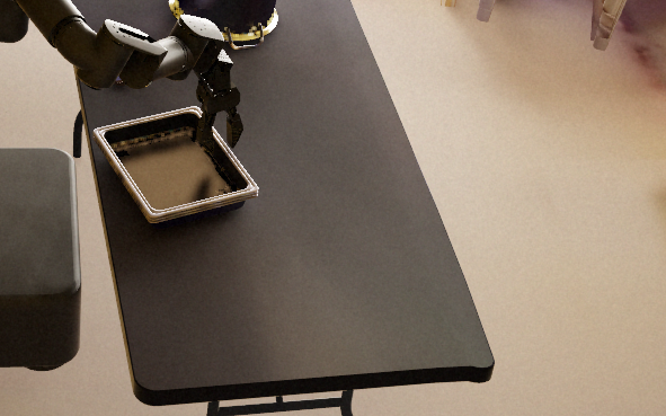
How far from pixel 15,226 is the metal pan at 149,144? (in meters) Roughly 0.51m
Camera-to-metal pan at 149,144 range? (in meters) Roughly 3.88m
From the camera, how far is pixel 188,155? (in meters) Roughly 3.87m
How far away from the viewer does pixel 7,10 sit? (in meters) Roughly 3.71m
Let me know the depth of pixel 15,226. (in meters) Roughly 4.19m
